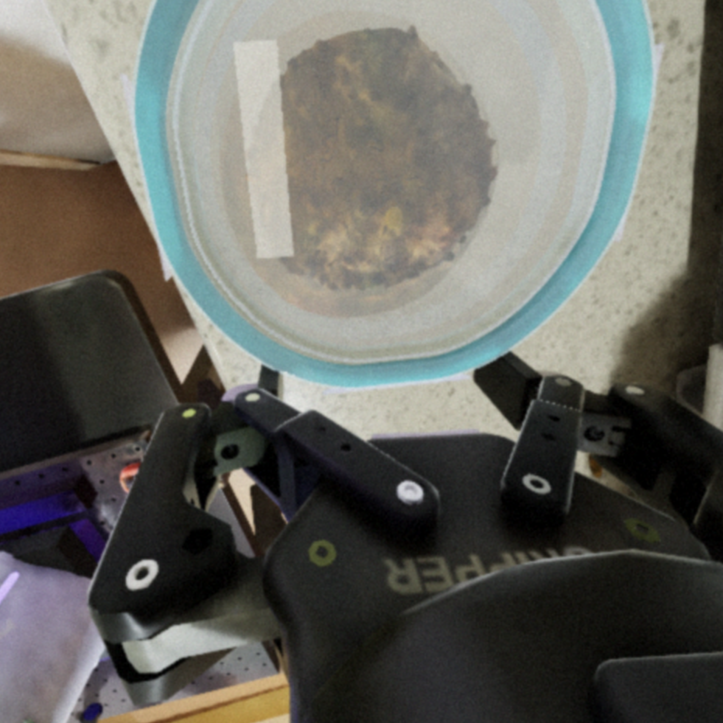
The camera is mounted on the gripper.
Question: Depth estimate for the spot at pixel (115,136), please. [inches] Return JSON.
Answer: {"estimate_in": 5.9}

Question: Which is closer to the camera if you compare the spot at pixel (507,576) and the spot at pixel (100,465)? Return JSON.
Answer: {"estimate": "spot at pixel (507,576)"}

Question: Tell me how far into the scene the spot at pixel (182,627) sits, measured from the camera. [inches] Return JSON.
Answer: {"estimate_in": 2.6}

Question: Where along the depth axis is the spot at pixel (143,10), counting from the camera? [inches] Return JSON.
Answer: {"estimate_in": 5.1}

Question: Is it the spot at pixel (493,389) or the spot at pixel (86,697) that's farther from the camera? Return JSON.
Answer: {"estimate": "spot at pixel (86,697)"}

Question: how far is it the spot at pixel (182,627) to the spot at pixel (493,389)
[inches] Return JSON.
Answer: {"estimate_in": 5.1}

